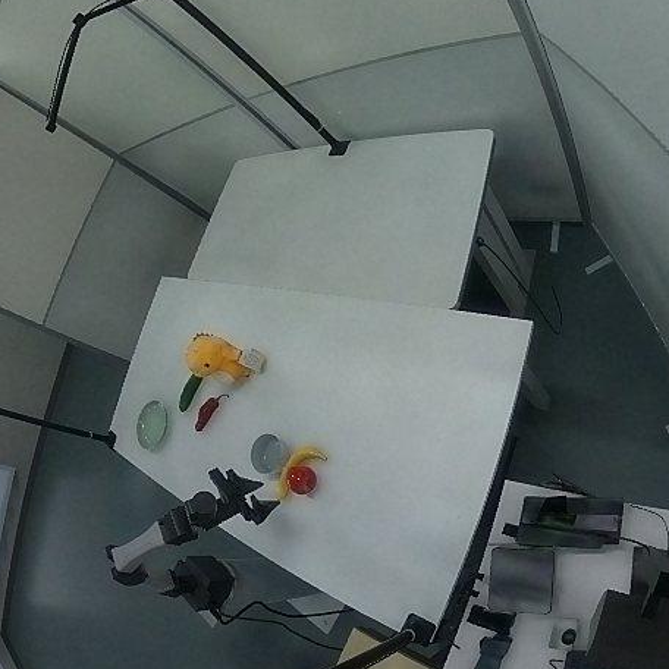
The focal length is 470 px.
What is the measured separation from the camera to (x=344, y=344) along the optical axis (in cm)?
132.7

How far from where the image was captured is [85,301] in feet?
7.202

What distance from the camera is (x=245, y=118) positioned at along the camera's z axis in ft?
5.414

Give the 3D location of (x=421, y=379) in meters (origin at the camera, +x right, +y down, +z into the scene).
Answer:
(0.219, 0.112, 1.158)

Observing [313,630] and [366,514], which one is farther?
[313,630]

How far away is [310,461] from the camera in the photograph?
4.148 feet

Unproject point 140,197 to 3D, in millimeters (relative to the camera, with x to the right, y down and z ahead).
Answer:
(-1053, -752, 2324)

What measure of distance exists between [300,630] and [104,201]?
234.7cm

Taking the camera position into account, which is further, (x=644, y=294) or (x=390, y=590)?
(x=644, y=294)

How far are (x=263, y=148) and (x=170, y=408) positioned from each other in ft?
3.699

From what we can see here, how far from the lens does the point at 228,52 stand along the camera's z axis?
129.6cm

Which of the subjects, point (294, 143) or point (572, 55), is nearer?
point (572, 55)

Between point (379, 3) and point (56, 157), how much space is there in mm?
1745

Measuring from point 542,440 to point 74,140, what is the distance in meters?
2.520

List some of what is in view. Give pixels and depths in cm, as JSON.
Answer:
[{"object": "orange toy dinosaur", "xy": [214, 348], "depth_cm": 137.1}, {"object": "monitor", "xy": [665, 608], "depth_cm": 51.7}]

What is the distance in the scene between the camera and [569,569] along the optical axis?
83.8 centimetres

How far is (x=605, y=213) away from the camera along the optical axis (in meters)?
1.373

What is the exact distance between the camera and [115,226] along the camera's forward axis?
7.369ft
